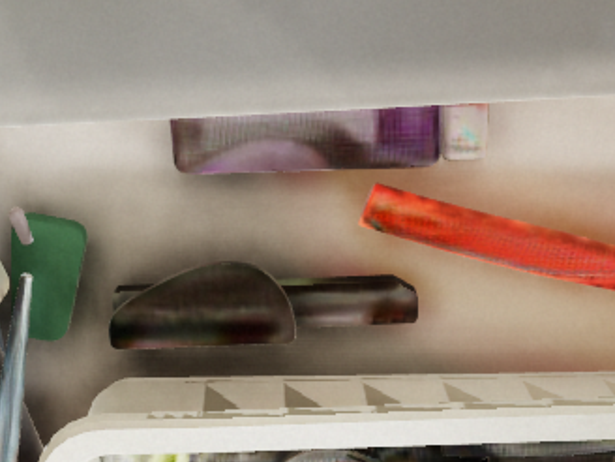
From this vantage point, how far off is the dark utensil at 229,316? Somewhere near 225 millimeters.
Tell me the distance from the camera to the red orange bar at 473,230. Somewhere near 228 millimeters.
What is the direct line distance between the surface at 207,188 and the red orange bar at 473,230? Looks like 70 millimeters.
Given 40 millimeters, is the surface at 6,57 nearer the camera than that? No.
